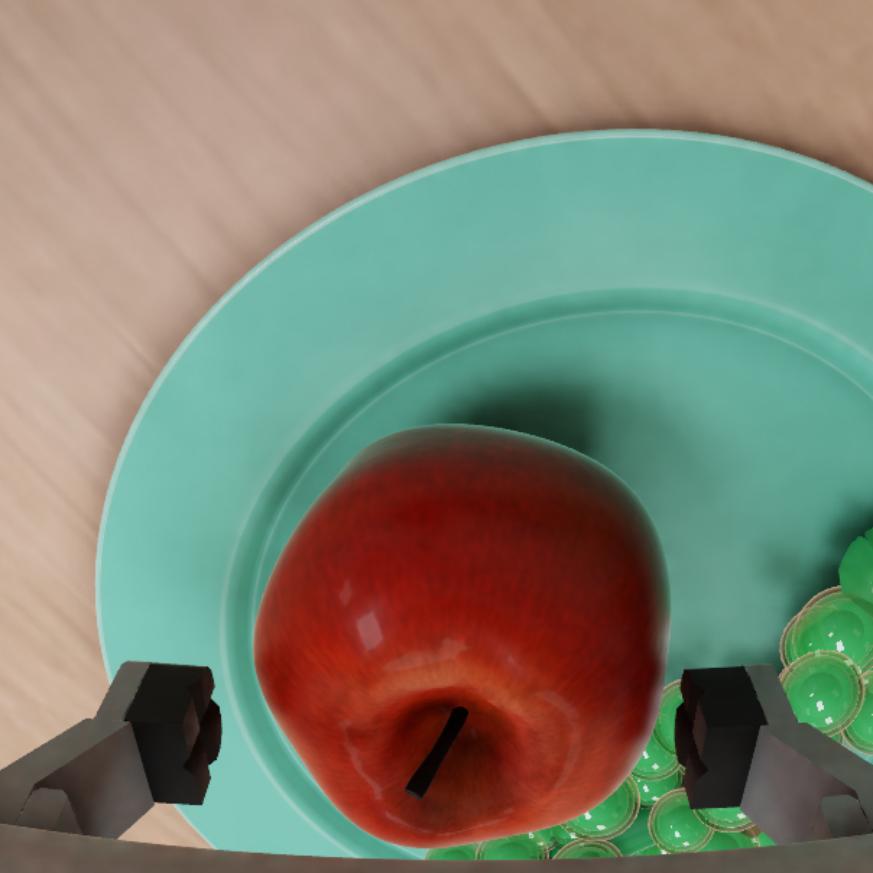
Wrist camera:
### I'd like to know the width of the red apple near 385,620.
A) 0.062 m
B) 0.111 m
A

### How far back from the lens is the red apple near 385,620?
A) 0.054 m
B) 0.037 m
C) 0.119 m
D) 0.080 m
C

